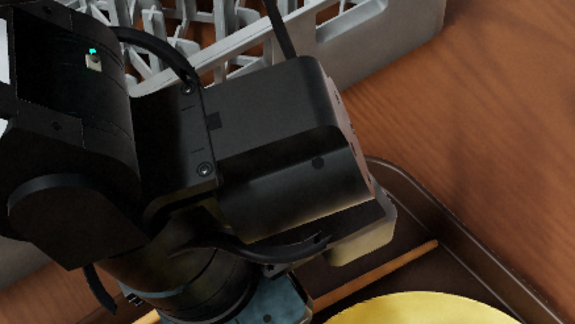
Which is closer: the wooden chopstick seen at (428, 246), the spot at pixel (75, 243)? The spot at pixel (75, 243)
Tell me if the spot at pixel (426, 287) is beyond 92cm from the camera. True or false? False
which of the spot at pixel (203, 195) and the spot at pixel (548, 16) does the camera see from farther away The spot at pixel (548, 16)
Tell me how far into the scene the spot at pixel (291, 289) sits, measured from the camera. 48.2cm
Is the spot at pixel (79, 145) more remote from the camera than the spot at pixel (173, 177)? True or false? False
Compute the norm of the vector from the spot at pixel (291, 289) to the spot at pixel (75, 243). 14.6cm
